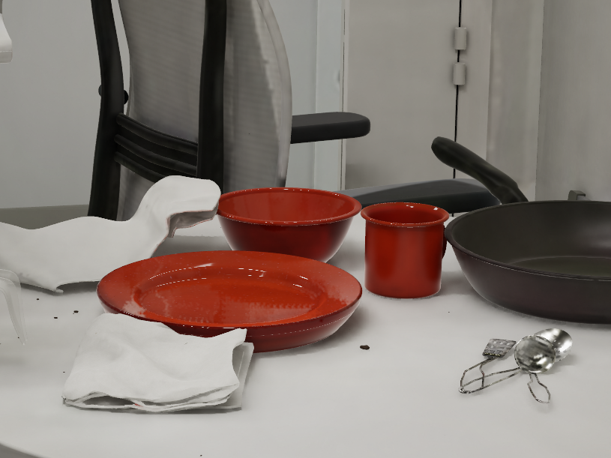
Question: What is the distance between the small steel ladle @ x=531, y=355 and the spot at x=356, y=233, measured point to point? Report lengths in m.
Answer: 0.50

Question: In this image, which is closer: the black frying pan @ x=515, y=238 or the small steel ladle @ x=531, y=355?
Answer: small steel ladle

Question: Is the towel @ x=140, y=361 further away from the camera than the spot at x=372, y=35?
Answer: nope

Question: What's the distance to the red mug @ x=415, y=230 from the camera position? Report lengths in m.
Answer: 2.20

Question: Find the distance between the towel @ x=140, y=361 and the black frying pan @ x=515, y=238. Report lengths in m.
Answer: 0.60

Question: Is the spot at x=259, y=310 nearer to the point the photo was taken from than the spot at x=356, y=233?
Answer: yep

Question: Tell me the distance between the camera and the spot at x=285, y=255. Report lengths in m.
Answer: 2.25

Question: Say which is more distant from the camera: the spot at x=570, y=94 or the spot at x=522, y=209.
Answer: spot at x=570, y=94

